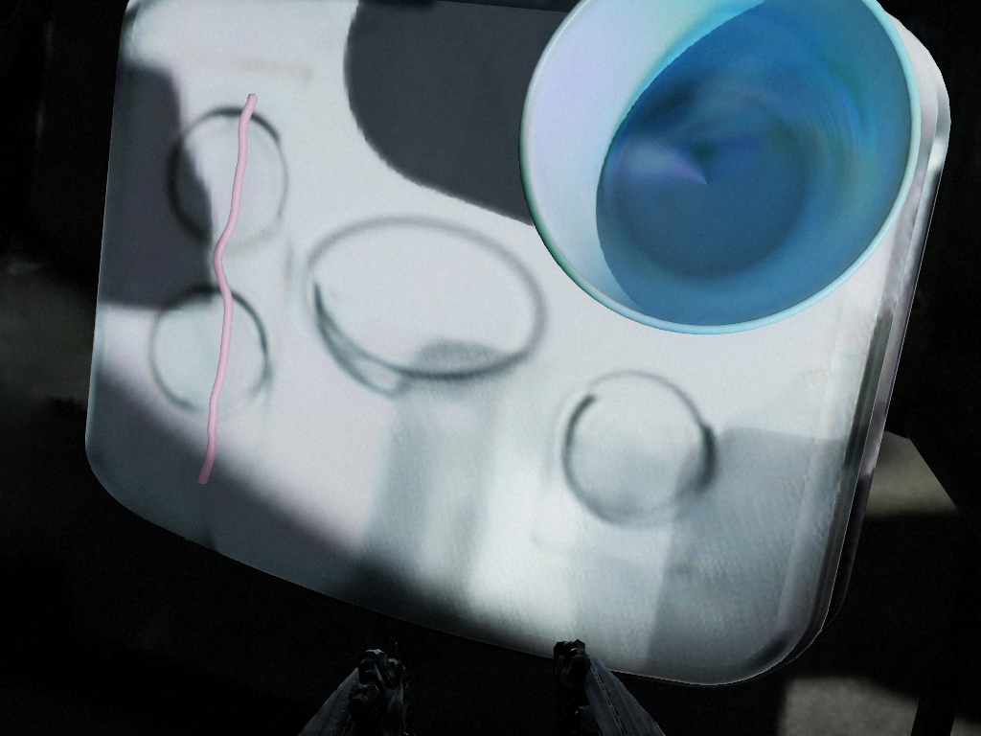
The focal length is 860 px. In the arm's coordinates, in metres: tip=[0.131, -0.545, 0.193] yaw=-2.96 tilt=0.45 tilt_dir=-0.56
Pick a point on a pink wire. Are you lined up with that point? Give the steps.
Pink wire: at (238, 172)
Where the gripper would land: (671, 437)
Error right in the picture ≈ -0.137 m
Error up in the picture ≈ 0.084 m
Picture right, in the arm's axes = (cos(yaw), sin(yaw)) = (cos(-2.96), sin(-2.96)) = (-0.984, -0.181)
Picture up, in the arm's axes = (-sin(yaw), cos(yaw)) = (0.181, -0.984)
Move = error right * picture right + error up * picture up = -0.137 * (-0.984, -0.181) + 0.084 * (0.181, -0.984) = (0.150, -0.058) m
Target = tip + move = (0.131, -0.545) + (0.150, -0.058) = (0.281, -0.603) m
Distance to move = sqrt(0.150^2 + (-0.058)^2) = 0.161 m
Lined up (within 0.02 m)? 0.161 >= 0.02, so no
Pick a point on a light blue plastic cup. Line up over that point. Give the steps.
Light blue plastic cup: at (677, 192)
Where the gripper would land: (671, 437)
Error right in the picture ≈ 0.002 m
Error up in the picture ≈ 0.073 m
Picture right, in the arm's axes = (cos(yaw), sin(yaw)) = (cos(-2.96), sin(-2.96)) = (-0.984, -0.181)
Picture up, in the arm's axes = (-sin(yaw), cos(yaw)) = (0.181, -0.984)
Move = error right * picture right + error up * picture up = 0.002 * (-0.984, -0.181) + 0.073 * (0.181, -0.984) = (0.011, -0.072) m
Target = tip + move = (0.131, -0.545) + (0.011, -0.072) = (0.142, -0.617) m
Distance to move = sqrt(0.011^2 + (-0.072)^2) = 0.073 m
Lined up before moving (within 0.02 m)? 0.073 >= 0.02, so no
